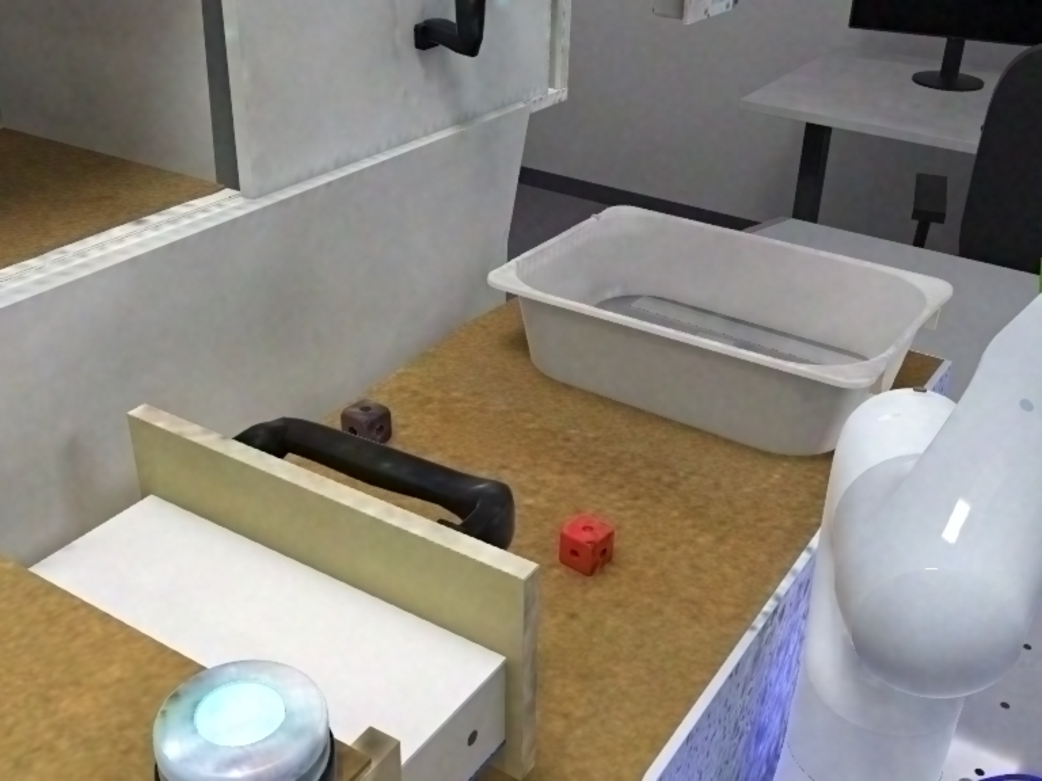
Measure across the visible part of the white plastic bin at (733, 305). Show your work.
True span ~ 41.8 cm
Edges: (487, 277), (896, 375)
Span in the image = sqrt((896 - 487)**2 + (375 - 277)**2) = 421 px
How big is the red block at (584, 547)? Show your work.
True span ~ 4.4 cm
Edges: (574, 569), (598, 520)
Span in the image = sqrt((598 - 574)**2 + (569 - 520)**2) = 55 px
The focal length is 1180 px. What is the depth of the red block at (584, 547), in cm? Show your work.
Distance = focal length * true span / span in the image = 1180 * 4.4 / 55 = 94.4 cm
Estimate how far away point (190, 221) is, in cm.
96.3
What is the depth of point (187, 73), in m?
1.013
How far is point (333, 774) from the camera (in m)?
0.457
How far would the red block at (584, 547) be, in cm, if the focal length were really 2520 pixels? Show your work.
Distance = focal length * true span / span in the image = 2520 * 4.4 / 55 = 201.6 cm
